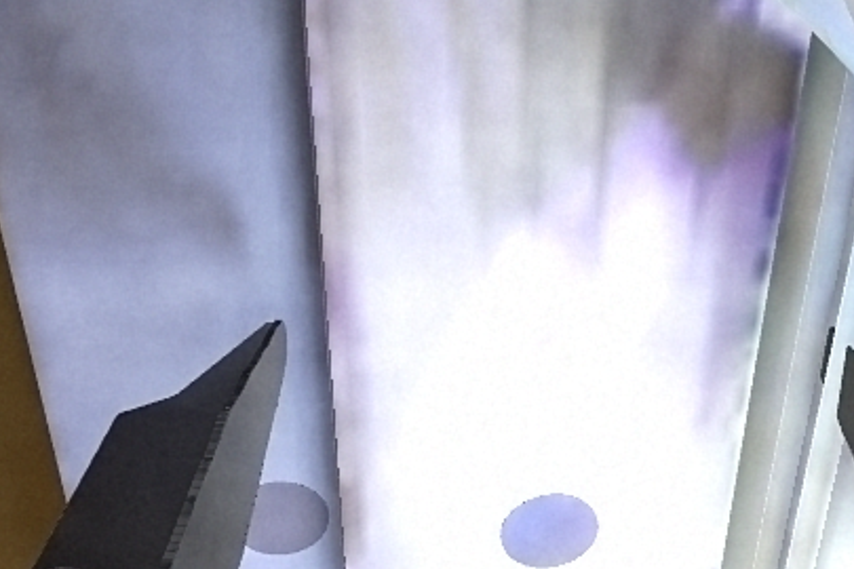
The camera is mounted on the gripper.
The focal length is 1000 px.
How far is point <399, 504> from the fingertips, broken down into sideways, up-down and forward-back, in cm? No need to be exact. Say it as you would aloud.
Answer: left: two centimetres; down: four centimetres; forward: one centimetre
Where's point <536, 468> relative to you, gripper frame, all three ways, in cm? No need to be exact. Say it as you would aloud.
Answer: left: zero centimetres; down: four centimetres; forward: one centimetre
